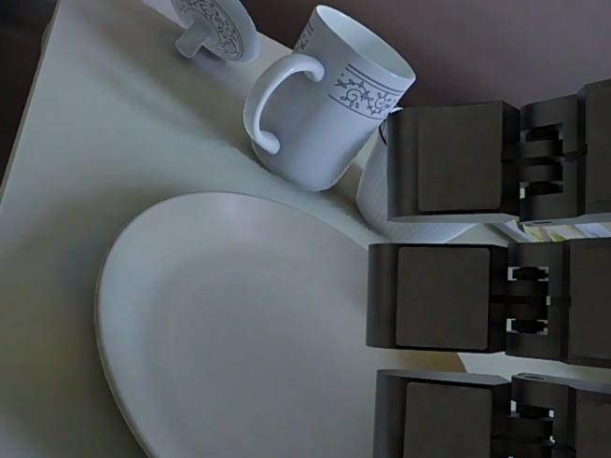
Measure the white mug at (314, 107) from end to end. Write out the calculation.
Actual size ≈ 12.6 cm
Edges: (268, 167), (372, 32)
Size in pixels = √((372 - 268)² + (167 - 32)²) = 170 px
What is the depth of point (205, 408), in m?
0.204
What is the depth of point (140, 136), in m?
0.317
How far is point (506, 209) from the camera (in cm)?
13.3
